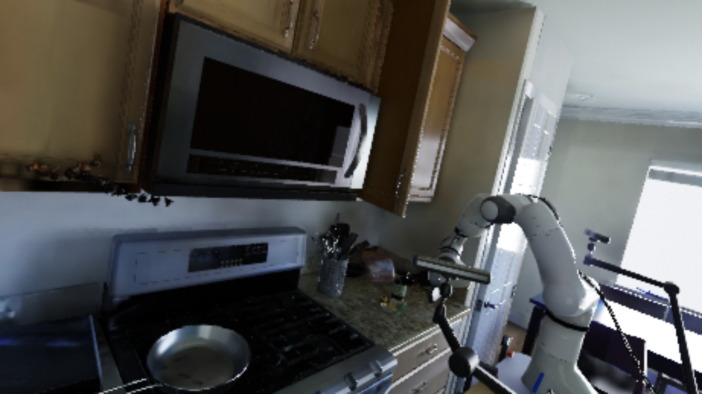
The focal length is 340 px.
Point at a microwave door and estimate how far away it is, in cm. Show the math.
Position in the image: (253, 114)
Edges: (253, 187), (274, 56)
Span in pixels = √((274 - 253)² + (187 - 56)²) = 133 px
Physical span ≈ 37.9 cm
Distance = focal length · physical span / span in pixels = 340 · 37.9 / 133 = 96.9 cm
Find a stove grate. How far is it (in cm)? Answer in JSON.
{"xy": [259, 379], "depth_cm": 94.4}
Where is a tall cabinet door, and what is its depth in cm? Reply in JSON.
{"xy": [70, 98], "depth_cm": 73.3}
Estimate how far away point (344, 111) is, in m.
1.177
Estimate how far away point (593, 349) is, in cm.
190.1
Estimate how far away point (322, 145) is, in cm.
113.8
